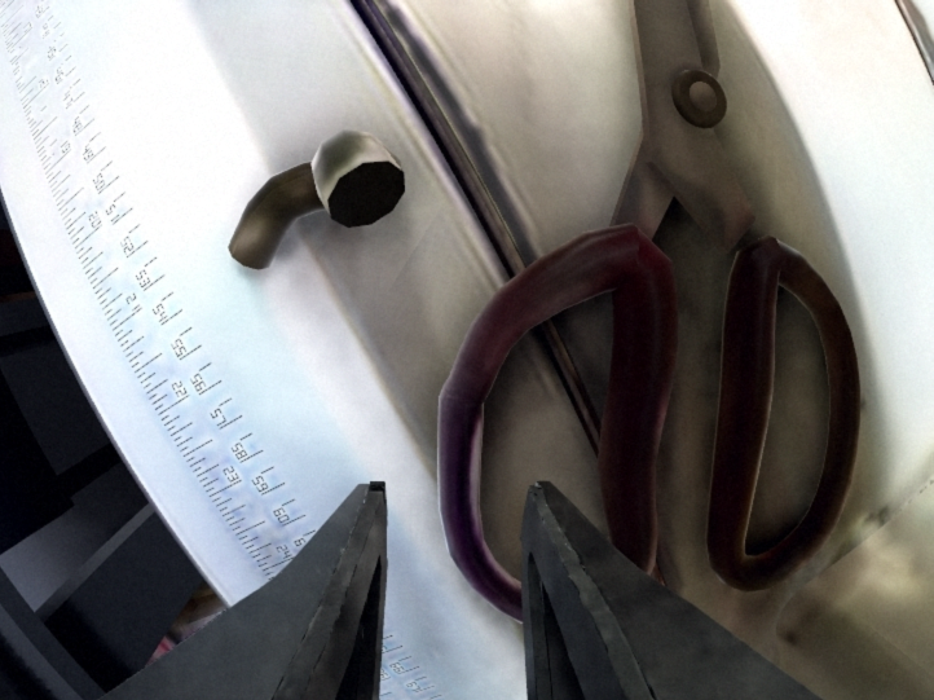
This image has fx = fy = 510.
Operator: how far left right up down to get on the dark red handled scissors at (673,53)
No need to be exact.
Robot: Roughly 5 cm to the right and 9 cm up.
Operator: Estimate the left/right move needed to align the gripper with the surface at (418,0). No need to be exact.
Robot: It comes to 1 cm to the left.
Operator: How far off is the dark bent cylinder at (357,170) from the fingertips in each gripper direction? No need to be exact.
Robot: That's 2 cm to the left, 6 cm up and 2 cm forward.
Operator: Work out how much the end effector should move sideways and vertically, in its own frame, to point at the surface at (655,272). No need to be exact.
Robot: The sideways and vertical offset from the gripper's axis to the surface at (655,272) is 4 cm to the right and 4 cm up.
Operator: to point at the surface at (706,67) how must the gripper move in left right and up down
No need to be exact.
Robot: 6 cm to the right and 9 cm up in the gripper's frame.
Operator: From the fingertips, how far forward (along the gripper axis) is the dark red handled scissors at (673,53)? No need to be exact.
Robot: Roughly 5 cm.
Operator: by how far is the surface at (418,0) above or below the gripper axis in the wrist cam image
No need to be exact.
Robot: It's 10 cm up.
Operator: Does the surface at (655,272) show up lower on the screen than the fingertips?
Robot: No.
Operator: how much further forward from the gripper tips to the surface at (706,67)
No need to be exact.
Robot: Looks like 5 cm.
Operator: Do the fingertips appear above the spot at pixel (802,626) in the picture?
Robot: Yes.
